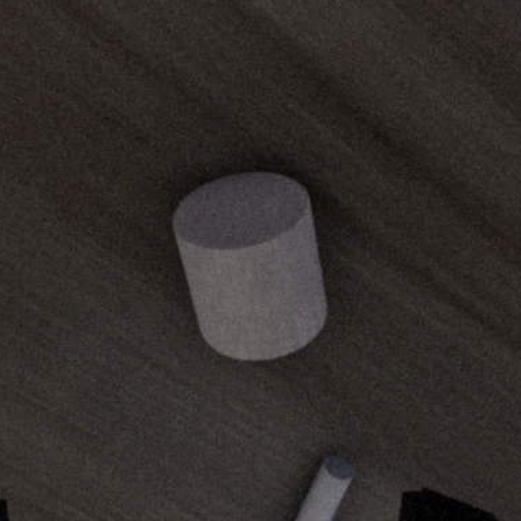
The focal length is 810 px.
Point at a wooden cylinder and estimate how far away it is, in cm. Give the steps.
Pixel: (263, 299)
Edges: (235, 174), (266, 360)
Apparent span = √((266 - 235)² + (360 - 174)²) = 189 px
True span ≈ 4.1 cm
Depth = focal length · true span / apparent span = 810 · 4.1 / 189 = 17.6 cm
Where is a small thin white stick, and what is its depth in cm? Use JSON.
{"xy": [326, 493], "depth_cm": 22.5}
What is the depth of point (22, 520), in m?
0.242
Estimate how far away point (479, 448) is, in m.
0.229
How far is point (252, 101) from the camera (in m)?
0.174
